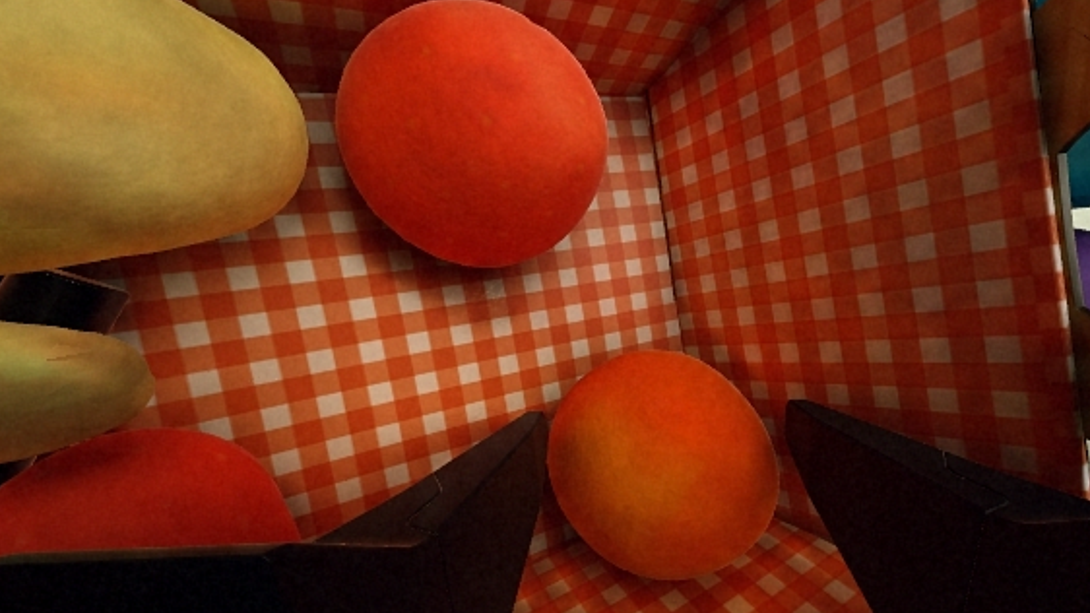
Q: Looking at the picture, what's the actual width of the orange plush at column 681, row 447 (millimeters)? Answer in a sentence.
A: The span of the orange plush at column 681, row 447 from edge to edge is 55 millimeters.
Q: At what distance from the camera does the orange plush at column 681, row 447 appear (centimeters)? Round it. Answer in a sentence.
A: From the lens, the orange plush at column 681, row 447 is about 9 centimeters away.
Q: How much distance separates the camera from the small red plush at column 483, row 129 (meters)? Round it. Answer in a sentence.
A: The small red plush at column 483, row 129 is at a depth of 0.07 meters.
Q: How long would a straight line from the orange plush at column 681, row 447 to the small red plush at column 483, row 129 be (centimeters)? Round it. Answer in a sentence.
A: A straight line from the orange plush at column 681, row 447 to the small red plush at column 483, row 129 would be 7 centimeters long.
